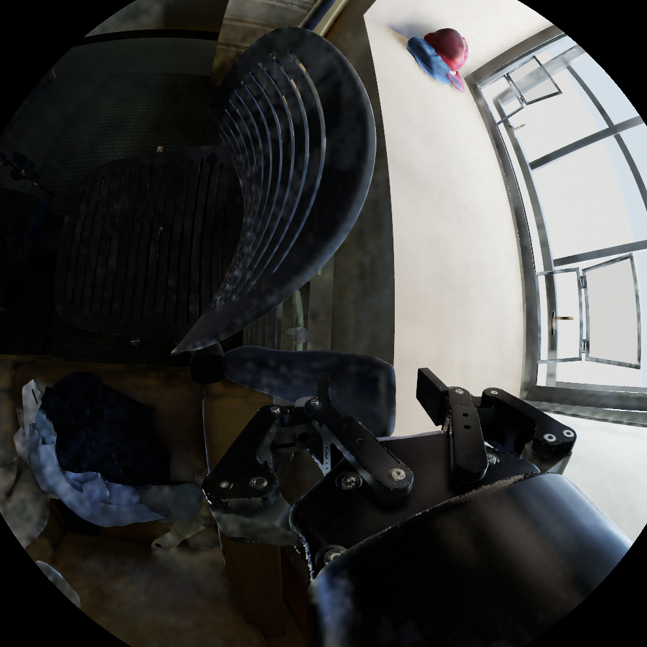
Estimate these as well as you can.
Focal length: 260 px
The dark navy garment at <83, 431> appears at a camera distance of 305 millimeters.
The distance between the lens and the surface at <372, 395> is 151 millimeters.
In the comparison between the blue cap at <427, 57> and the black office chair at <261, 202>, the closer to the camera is the black office chair.
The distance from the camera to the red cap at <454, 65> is 470 millimeters.
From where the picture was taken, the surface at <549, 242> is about 591 millimeters away.
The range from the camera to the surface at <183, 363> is 792 millimeters.
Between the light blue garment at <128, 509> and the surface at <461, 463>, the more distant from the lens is the light blue garment at <128, 509>.
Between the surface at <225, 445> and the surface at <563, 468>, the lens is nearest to the surface at <563, 468>.
